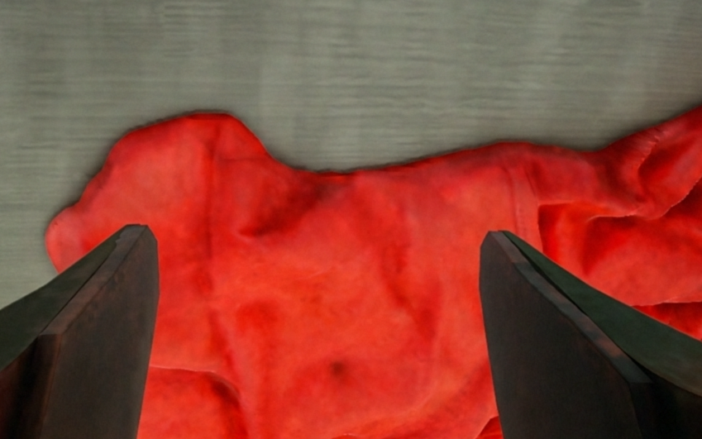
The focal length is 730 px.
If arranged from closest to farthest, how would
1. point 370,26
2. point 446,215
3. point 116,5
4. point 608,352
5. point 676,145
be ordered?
point 608,352, point 116,5, point 370,26, point 446,215, point 676,145

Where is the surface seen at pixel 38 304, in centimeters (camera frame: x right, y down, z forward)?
(-4.4, 1.2, 10.3)

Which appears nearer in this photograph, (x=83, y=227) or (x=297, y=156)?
(x=83, y=227)

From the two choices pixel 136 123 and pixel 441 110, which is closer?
pixel 136 123

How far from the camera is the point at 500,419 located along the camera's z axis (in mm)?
143

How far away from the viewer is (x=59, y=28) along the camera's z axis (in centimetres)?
21.2

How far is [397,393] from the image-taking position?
0.272 meters

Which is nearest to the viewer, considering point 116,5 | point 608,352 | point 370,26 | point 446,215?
point 608,352

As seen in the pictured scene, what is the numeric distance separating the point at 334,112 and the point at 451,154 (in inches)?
1.94

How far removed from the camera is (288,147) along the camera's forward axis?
25.3cm

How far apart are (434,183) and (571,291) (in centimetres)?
15.8

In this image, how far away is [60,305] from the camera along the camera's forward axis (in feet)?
0.336

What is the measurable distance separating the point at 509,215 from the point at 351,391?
3.42 inches

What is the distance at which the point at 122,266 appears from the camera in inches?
4.76

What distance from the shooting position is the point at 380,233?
26.0 cm

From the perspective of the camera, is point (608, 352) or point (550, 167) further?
point (550, 167)

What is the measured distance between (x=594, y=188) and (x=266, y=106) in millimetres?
124

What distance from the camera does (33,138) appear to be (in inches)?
8.79

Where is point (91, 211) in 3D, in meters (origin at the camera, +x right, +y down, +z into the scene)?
(-0.081, -0.003, 0.228)

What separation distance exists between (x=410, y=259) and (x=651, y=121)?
0.121 meters

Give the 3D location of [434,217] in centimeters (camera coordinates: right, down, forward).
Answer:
(3.0, -0.1, 26.4)

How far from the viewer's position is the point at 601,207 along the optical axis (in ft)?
0.886

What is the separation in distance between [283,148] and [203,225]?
4.0 cm
